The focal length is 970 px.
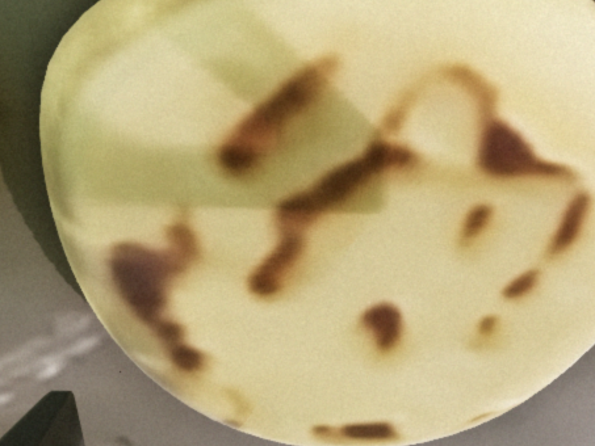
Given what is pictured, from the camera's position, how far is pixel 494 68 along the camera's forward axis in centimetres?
14.0

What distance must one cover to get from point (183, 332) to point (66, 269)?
1.28 inches

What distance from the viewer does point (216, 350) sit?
0.175 meters

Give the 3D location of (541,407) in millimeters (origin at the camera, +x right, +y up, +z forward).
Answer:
(53, -40, 210)

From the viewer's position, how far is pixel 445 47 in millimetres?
138

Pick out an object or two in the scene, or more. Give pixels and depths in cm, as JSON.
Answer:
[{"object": "flatbread", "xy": [311, 110], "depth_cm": 14.5}]

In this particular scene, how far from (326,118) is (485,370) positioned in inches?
2.37

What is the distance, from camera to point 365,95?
14.3 cm

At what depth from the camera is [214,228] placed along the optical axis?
0.158 meters

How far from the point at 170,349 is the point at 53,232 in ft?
0.108

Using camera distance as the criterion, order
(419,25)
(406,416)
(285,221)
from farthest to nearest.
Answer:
(406,416) > (285,221) > (419,25)

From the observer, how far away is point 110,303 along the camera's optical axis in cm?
17.0

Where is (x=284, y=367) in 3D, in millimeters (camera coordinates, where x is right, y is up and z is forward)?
(-2, -26, 177)

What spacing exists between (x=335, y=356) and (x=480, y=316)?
0.027 meters

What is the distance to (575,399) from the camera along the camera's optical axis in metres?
0.208

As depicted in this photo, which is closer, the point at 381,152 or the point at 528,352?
the point at 381,152

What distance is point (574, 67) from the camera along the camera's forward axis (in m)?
0.140

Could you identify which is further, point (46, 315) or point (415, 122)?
point (46, 315)
